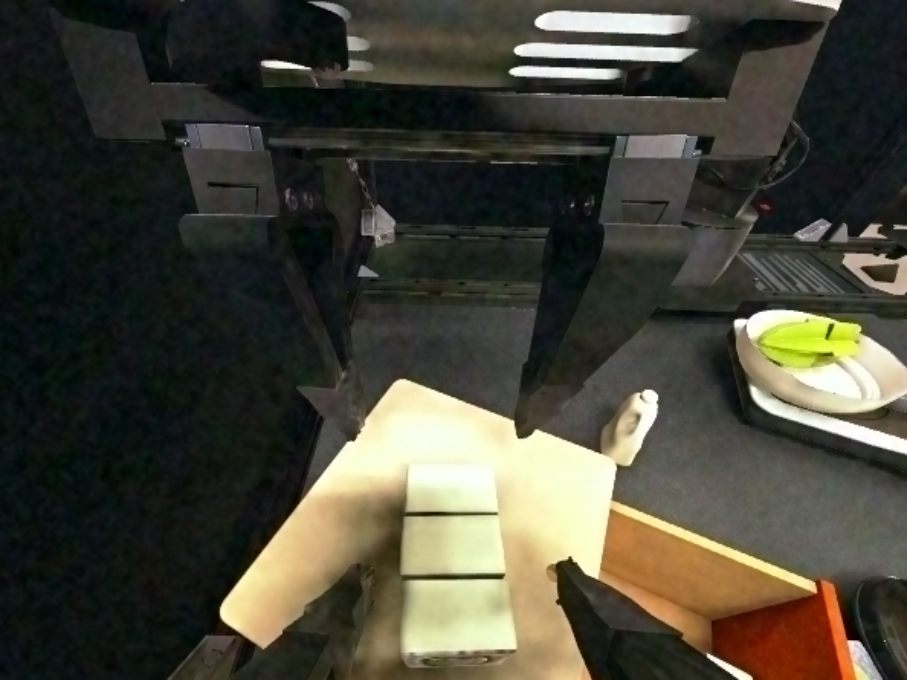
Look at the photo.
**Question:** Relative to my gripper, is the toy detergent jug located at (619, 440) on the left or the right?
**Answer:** right

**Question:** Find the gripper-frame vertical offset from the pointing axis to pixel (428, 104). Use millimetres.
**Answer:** up by 128

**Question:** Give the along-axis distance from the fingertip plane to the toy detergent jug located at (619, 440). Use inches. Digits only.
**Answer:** 6.7

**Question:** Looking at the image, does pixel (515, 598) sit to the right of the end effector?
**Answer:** yes

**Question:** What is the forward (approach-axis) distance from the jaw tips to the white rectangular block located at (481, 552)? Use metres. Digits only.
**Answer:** 0.009

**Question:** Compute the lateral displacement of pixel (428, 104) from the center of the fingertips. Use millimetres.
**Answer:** left by 10

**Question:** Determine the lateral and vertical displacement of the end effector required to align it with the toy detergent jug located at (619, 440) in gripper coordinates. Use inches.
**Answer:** right by 5.6, down by 2.1

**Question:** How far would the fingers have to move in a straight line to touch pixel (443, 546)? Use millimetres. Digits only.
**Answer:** 13

